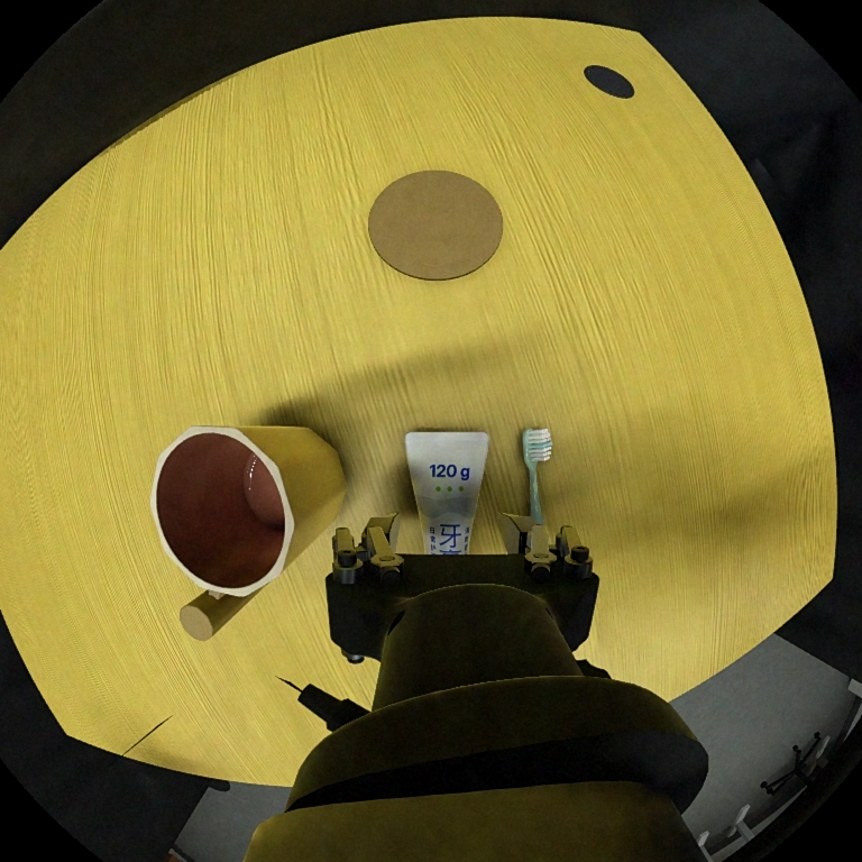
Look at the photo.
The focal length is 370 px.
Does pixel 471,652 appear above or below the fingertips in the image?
Pixel 471,652 appears below the fingertips in the image.
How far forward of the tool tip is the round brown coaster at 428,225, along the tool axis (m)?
The round brown coaster at 428,225 is 0.029 m ahead.
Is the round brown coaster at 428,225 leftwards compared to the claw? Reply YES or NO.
YES
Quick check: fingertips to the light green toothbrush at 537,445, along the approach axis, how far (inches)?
0.3 in more.
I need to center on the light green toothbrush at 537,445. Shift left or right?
That's right.
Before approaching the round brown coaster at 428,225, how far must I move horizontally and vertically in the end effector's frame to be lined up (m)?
It's 0.013 m left and 0.204 m up.
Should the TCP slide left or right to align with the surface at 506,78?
Right.
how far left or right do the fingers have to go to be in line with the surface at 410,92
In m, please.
Close to 0.031 m left.
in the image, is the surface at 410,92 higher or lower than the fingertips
In the image, the surface at 410,92 appears higher than the fingertips.
